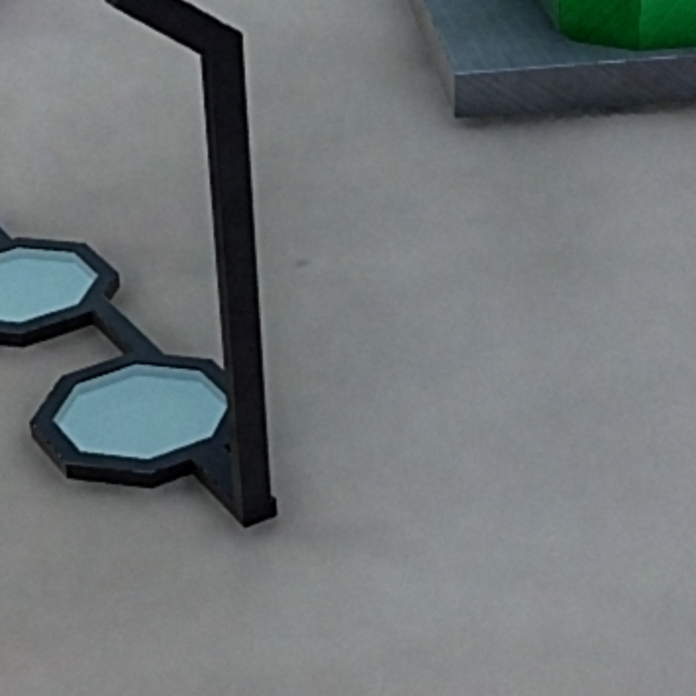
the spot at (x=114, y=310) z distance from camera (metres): 0.381
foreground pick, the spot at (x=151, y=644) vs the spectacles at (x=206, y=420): spot at (x=151, y=644)
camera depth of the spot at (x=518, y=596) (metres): 0.305
